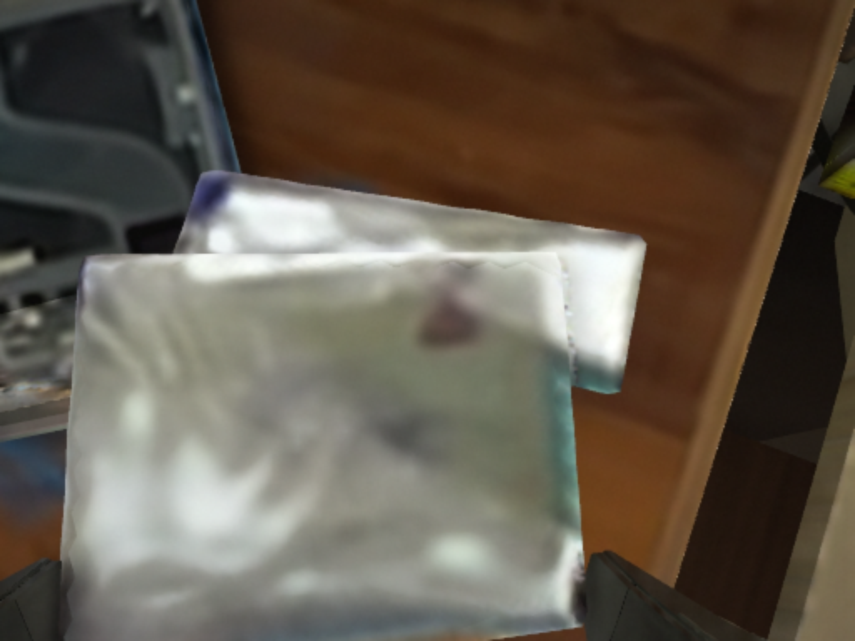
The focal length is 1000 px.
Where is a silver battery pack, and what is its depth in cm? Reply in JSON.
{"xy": [216, 384], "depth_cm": 14.6}
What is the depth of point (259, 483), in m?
0.14
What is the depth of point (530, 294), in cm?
15.4
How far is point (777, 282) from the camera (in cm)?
64.2
